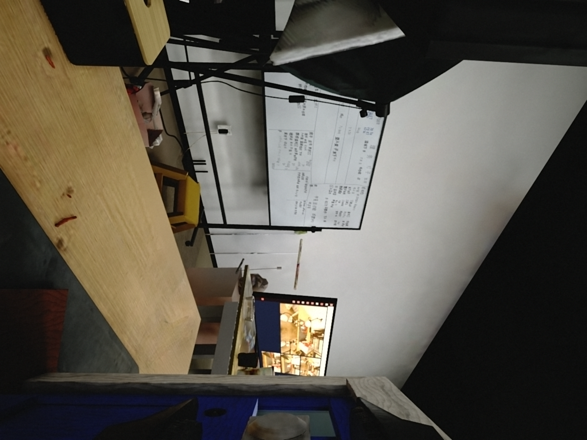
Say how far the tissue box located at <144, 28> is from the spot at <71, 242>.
~243 millimetres
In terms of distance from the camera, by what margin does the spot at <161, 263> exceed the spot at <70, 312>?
~253 millimetres
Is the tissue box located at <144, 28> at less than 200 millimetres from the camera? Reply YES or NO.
NO
